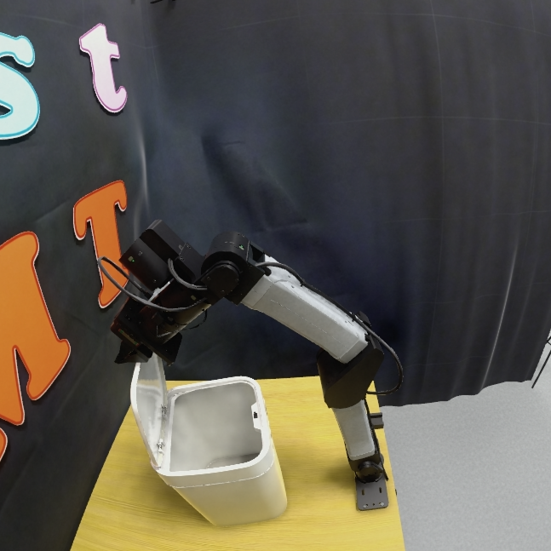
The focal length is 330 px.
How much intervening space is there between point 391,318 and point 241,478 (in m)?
1.060

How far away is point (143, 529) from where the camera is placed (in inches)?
23.03

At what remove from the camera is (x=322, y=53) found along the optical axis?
2.865 ft

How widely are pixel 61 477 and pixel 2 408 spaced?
0.973ft

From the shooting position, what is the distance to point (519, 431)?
1.248 metres

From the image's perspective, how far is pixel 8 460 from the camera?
37.6cm

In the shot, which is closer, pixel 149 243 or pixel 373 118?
pixel 149 243

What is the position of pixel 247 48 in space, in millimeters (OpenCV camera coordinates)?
(-101, -736, 889)

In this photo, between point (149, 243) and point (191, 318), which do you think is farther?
point (191, 318)

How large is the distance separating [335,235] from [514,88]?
0.920 metres

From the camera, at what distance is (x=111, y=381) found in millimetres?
838

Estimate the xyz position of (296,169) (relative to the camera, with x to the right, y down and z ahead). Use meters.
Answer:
(0.071, -0.363, 1.085)

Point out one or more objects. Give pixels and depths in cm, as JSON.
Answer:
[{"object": "white garbage bin", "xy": [199, 462], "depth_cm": 71.8}]

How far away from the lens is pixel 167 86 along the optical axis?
96.2 centimetres

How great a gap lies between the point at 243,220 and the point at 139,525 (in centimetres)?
102.6

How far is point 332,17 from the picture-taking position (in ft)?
2.661

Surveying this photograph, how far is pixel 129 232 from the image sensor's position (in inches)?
34.27

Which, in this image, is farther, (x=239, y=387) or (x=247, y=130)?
(x=247, y=130)
